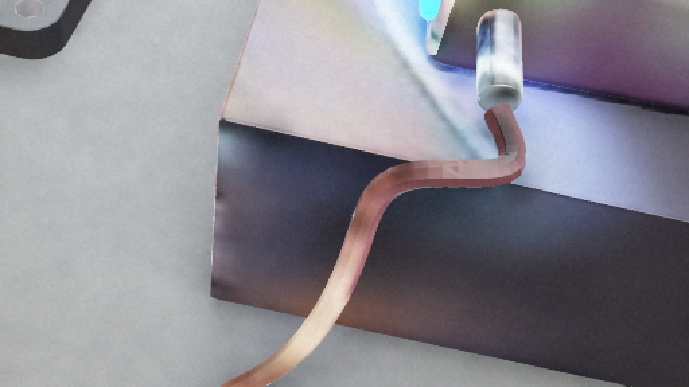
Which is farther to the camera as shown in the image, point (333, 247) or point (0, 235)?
point (0, 235)

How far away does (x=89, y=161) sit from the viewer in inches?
11.57

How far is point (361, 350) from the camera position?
10.49 inches

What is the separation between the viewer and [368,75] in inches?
8.35

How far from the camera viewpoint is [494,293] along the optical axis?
239mm

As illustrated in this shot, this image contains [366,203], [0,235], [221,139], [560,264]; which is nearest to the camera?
[366,203]

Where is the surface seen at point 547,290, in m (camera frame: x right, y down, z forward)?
(0.060, 0.029, 0.234)

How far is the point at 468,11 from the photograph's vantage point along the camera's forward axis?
19.8cm

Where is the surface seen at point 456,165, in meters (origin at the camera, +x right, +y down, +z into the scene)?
(0.023, -0.006, 0.165)

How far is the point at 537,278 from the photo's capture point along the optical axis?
230 mm

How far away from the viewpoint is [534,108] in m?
0.215

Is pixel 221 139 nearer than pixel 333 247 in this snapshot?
Yes

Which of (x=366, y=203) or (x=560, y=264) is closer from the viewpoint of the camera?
(x=366, y=203)

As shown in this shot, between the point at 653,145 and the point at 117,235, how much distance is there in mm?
177

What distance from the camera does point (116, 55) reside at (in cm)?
32.8

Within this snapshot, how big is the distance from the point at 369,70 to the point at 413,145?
2.7cm

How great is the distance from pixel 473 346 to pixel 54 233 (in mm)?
149

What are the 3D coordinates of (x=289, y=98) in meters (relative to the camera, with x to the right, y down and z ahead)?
(-0.014, -0.024, 0.203)

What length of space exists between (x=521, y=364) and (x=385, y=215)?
92mm

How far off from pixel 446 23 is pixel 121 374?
5.75 inches

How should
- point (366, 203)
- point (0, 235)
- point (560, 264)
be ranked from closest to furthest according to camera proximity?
point (366, 203) → point (560, 264) → point (0, 235)

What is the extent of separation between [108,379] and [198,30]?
0.162m

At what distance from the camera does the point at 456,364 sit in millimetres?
269
